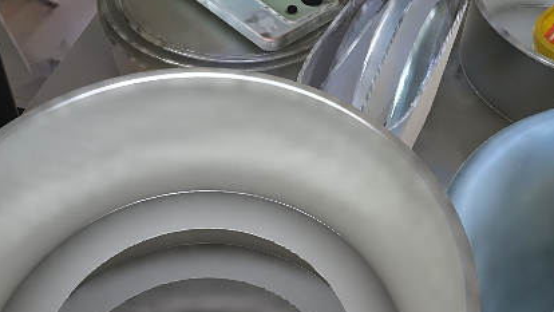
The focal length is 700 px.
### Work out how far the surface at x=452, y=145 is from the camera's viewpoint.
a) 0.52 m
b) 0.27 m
a) 0.52 m

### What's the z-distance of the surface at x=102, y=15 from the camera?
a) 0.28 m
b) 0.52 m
b) 0.52 m

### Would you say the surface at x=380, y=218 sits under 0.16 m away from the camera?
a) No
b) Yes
a) No

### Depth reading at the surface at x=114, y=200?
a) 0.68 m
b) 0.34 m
b) 0.34 m

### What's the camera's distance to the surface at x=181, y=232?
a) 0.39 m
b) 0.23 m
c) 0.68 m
a) 0.39 m

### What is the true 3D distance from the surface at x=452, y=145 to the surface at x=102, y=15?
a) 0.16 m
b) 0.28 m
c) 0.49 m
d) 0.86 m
b) 0.28 m

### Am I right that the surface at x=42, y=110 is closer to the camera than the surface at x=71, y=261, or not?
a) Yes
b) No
a) Yes

